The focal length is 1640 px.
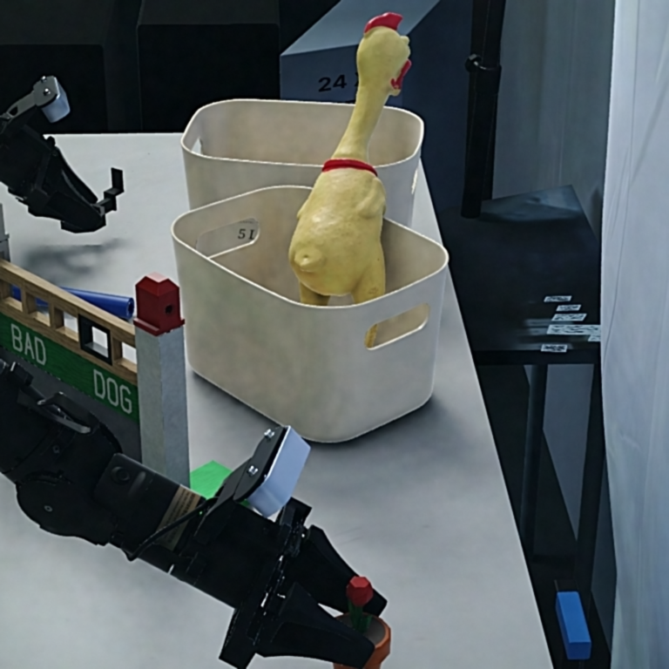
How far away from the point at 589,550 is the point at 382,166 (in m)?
0.682

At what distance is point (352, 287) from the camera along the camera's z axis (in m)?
1.500

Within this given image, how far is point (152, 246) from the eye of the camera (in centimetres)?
181.7

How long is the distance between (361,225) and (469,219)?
752 millimetres

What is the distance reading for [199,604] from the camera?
1.250 metres

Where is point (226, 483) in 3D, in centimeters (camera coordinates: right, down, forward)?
(-7.3, 10.0, 109.6)

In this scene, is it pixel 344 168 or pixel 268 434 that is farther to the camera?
pixel 344 168

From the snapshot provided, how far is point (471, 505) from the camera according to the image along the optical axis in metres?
1.371

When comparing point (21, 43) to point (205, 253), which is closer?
point (205, 253)

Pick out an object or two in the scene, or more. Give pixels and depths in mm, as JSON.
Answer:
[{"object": "plank", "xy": [70, 368], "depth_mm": 1392}, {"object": "yellow rubber chicken", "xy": [341, 202], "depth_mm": 1499}, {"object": "post cap", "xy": [159, 309], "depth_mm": 1264}, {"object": "trellis", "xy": [115, 358], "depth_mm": 1341}]

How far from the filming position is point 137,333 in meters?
1.290

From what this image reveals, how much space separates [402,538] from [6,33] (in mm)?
1785

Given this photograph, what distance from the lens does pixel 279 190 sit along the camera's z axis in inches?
62.78

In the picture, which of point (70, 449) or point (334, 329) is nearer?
point (70, 449)

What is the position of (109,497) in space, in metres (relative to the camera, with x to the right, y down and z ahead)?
(-0.149, 0.108, 1.082)

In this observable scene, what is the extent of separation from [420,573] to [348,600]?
17.5cm

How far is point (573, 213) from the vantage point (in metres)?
2.243

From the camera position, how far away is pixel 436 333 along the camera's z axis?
1473 millimetres
